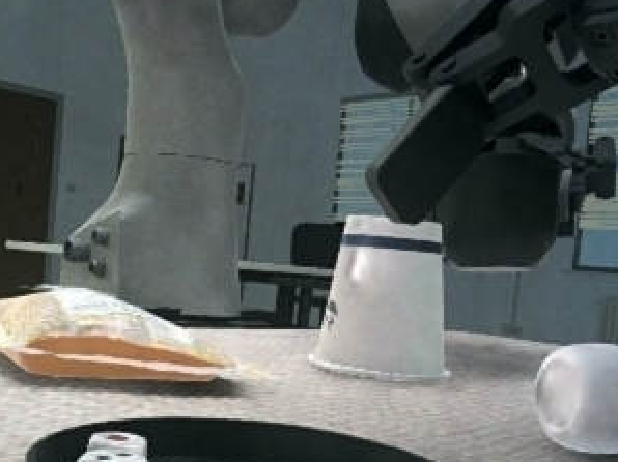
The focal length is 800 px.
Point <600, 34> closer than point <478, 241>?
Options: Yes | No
Yes
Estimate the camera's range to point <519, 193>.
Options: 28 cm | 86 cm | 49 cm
49 cm
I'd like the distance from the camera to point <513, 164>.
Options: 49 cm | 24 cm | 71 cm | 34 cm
49 cm
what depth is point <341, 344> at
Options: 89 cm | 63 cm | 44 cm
44 cm
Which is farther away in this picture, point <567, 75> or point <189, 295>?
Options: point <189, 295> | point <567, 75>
point <189, 295>
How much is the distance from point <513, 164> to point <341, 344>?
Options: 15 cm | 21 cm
15 cm
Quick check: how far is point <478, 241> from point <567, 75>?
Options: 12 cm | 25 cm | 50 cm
25 cm
